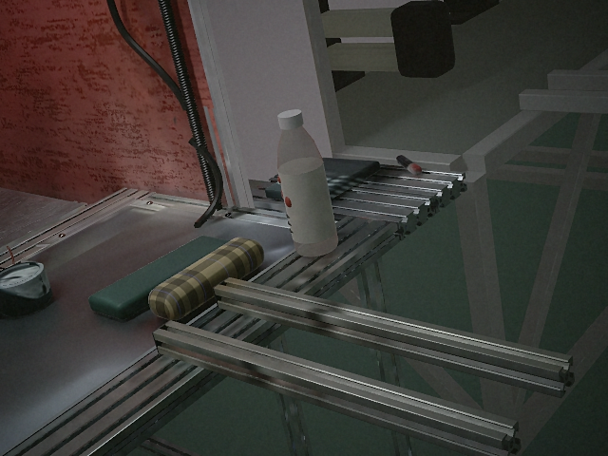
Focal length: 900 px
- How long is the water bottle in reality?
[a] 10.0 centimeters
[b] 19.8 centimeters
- b
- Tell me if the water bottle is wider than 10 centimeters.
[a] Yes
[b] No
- b
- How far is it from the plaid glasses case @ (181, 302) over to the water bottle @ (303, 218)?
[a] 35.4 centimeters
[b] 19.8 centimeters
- b
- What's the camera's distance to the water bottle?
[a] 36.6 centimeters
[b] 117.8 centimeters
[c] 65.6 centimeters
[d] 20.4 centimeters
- b
